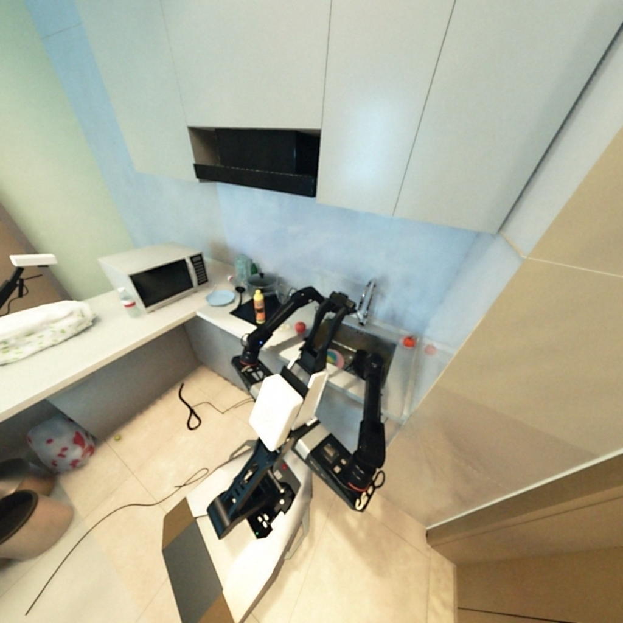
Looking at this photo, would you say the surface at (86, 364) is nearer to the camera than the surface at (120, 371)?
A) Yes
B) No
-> A
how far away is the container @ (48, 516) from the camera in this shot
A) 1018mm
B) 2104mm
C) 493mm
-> A
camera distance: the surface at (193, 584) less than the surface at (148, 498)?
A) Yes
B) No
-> A
